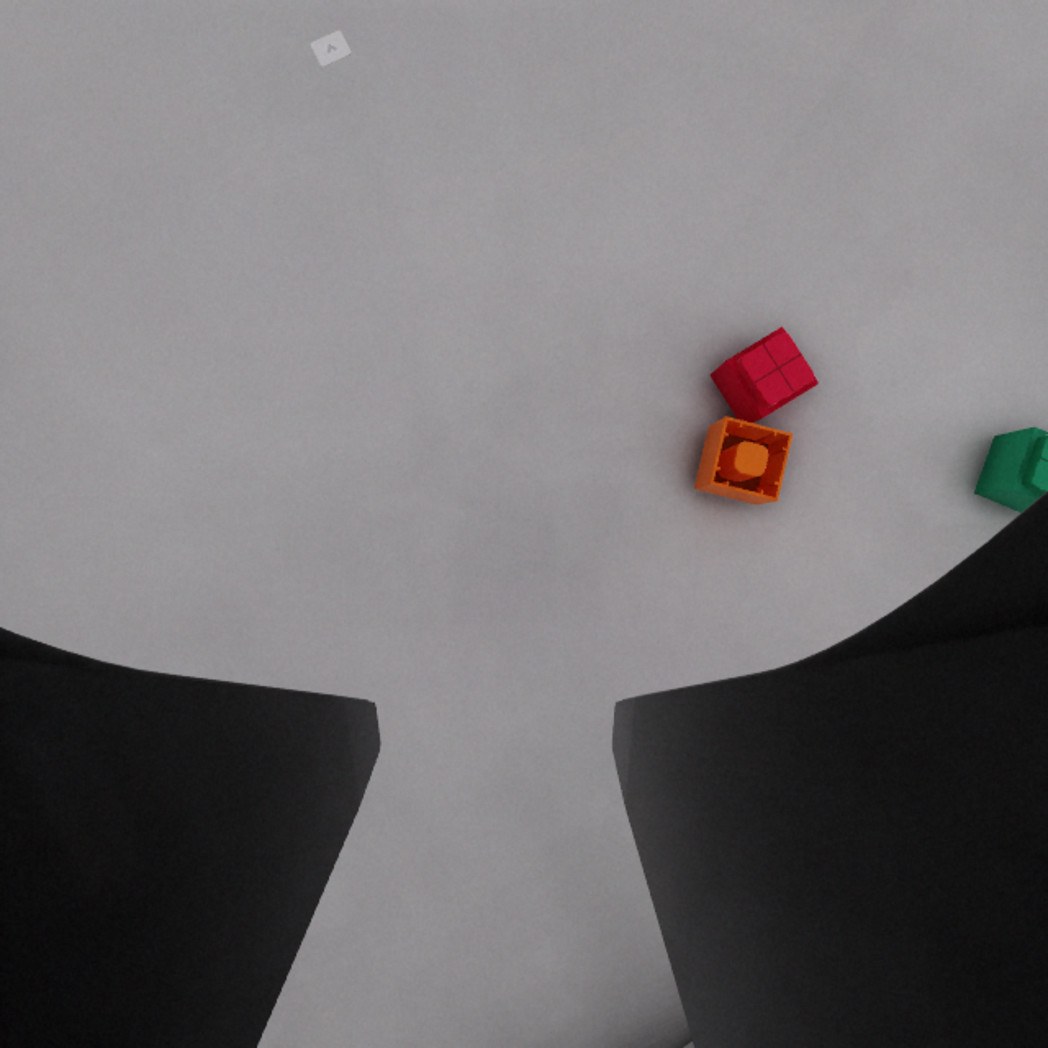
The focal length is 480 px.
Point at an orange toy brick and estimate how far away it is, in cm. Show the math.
Position in the image: (754, 457)
Edges: (734, 499), (753, 424)
Apparent size = √((753 - 734)² + (499 - 424)²) = 77 px
True size ≈ 3.5 cm
Distance from the camera = focal length · true size / apparent size = 480 · 3.5 / 77 = 21.8 cm
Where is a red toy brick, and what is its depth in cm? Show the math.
Position in the image: (760, 370)
Edges: (746, 349), (781, 405)
Apparent size = √((781 - 746)² + (405 - 349)²) = 66 px
True size ≈ 3.1 cm
Distance from the camera = focal length · true size / apparent size = 480 · 3.1 / 66 = 22.5 cm
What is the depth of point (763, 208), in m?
0.249
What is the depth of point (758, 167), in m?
0.250
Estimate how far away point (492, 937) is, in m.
0.229
